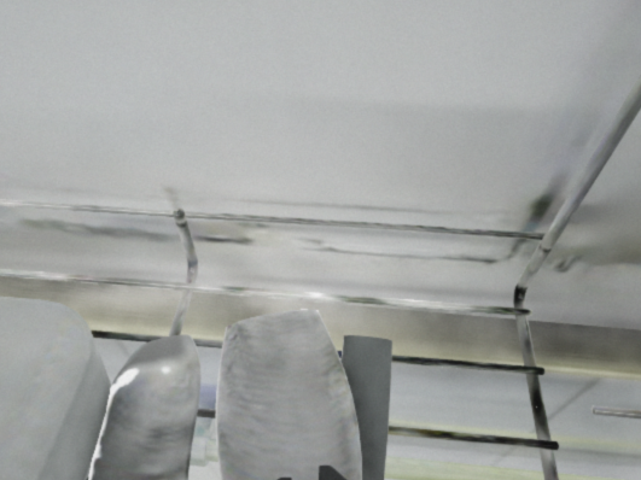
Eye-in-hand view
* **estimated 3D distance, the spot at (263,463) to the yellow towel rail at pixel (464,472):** 21 centimetres
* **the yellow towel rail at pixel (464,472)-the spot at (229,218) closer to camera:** The spot at (229,218)
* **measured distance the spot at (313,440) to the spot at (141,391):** 6 centimetres
